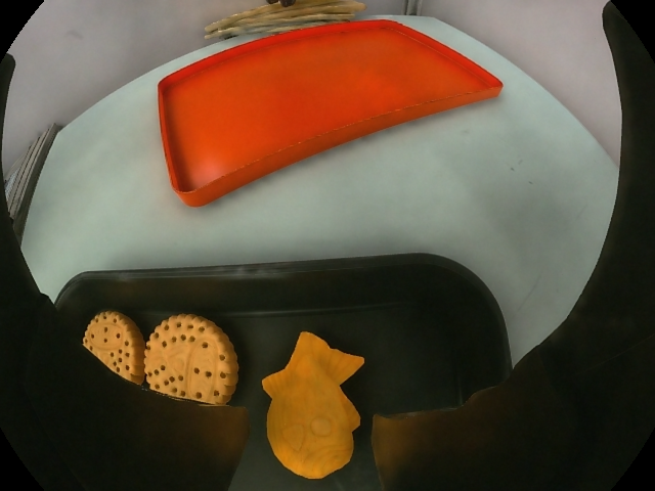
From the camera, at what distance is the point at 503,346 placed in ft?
0.27

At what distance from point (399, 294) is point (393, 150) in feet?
0.32

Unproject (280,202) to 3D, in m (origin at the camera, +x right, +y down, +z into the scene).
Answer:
(-0.026, -0.024, 0.142)

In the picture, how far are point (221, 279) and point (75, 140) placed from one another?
327 mm

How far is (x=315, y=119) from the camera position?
173 mm

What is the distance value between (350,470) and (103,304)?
15.8 centimetres

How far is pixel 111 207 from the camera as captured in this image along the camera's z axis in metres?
0.14

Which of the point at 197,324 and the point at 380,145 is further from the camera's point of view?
the point at 380,145

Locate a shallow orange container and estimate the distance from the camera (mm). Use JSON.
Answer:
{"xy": [338, 97], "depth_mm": 186}

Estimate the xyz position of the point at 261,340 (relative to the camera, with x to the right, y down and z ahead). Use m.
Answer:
(-0.030, 0.043, 0.109)

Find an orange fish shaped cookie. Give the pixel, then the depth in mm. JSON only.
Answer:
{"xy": [309, 416], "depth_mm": 78}

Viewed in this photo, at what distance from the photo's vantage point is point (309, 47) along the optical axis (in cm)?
23.7

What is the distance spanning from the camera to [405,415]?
54 millimetres

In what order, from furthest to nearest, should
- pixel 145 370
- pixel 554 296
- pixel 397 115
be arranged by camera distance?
pixel 397 115 → pixel 554 296 → pixel 145 370

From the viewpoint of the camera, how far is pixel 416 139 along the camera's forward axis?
16.5cm

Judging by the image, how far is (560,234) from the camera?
134mm

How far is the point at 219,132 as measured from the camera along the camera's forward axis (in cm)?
17.0
